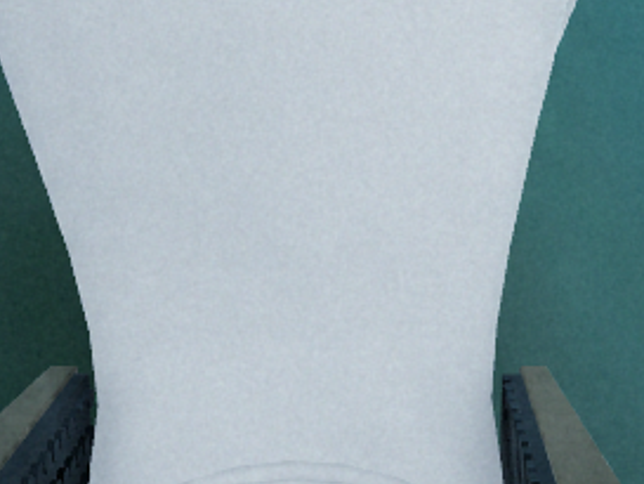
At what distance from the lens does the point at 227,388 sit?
7.25 inches

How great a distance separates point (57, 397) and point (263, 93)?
5.6 centimetres

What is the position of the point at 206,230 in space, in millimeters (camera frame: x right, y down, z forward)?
(-17, -2, 177)

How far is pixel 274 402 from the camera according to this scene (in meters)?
0.184

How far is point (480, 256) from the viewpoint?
0.179 metres

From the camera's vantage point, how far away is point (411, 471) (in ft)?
0.596

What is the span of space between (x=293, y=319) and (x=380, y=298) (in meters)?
0.014

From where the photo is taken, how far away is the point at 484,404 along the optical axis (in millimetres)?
186

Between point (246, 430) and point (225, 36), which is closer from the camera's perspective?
point (225, 36)

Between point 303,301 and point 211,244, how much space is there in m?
0.016

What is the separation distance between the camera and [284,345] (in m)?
0.183

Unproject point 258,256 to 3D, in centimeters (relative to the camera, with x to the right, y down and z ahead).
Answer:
(-0.9, 0.2, 17.9)

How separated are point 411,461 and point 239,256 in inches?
1.58

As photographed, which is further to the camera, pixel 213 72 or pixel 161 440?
pixel 161 440

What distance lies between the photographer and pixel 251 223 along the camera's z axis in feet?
0.578

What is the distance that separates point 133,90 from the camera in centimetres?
16.6

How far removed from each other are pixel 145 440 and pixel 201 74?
0.057 metres

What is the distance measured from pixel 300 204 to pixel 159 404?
3.9 centimetres

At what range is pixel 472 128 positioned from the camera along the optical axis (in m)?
0.168

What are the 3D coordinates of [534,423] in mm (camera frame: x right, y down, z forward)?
(30, 25, 168)

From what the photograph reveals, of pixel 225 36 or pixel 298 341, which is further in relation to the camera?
pixel 298 341
